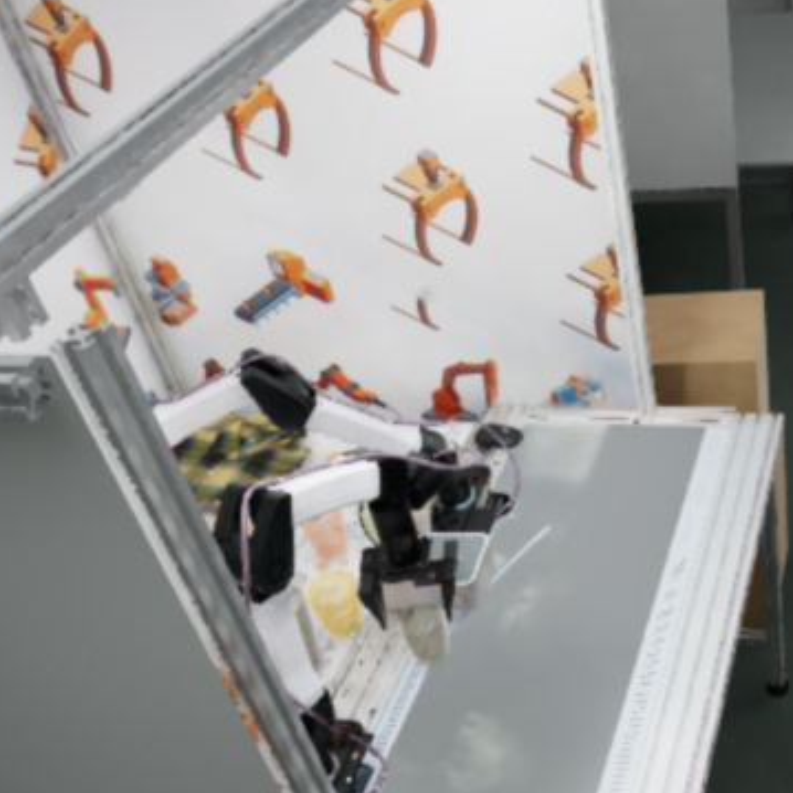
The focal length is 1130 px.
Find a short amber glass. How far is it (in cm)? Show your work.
Pixel: (341, 617)
Endpoints: (323, 572), (354, 635)
Apparent size = sqrt((354 - 323)^2 + (635 - 572)^2) = 70 px
True size: about 11.5 cm
Distance = focal length * true size / apparent size = 1130 * 11.5 / 70 = 185.6 cm
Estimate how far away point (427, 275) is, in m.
2.106
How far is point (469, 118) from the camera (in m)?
1.872
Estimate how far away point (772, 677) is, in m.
2.537
